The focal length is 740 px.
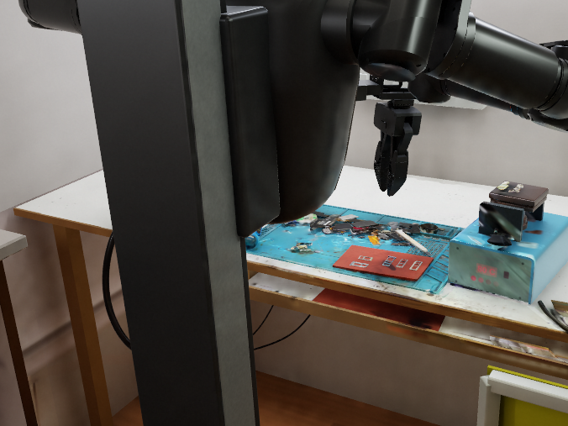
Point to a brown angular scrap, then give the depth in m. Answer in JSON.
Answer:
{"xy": [567, 312], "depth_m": 1.237}

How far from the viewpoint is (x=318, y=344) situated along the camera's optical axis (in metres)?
2.32

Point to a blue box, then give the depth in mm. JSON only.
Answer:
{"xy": [491, 247], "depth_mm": 1300}

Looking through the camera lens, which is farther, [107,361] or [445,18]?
[107,361]

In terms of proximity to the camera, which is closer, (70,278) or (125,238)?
(125,238)

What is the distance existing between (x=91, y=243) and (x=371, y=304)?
40.04 inches

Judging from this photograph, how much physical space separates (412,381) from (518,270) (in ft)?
3.24

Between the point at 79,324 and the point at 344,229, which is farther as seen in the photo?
the point at 79,324

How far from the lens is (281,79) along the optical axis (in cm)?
93.4

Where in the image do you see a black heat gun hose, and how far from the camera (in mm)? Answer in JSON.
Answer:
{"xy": [118, 328], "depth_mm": 1680}

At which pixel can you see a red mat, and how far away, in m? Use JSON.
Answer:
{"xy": [344, 263], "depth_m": 1.464}

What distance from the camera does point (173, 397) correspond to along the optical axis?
3.370 ft

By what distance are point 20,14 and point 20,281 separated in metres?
0.66

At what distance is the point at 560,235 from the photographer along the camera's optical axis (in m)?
1.36

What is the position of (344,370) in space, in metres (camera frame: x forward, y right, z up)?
(2.303, 0.187, -0.492)

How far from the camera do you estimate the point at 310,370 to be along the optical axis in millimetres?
2376

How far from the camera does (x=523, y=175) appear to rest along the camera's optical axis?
70.17 inches

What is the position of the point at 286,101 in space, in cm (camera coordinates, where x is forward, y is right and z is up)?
(94.6, 0.3, 14.2)

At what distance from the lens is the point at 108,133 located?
908 mm

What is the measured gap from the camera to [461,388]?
2097mm

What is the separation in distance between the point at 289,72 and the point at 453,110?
0.98 metres
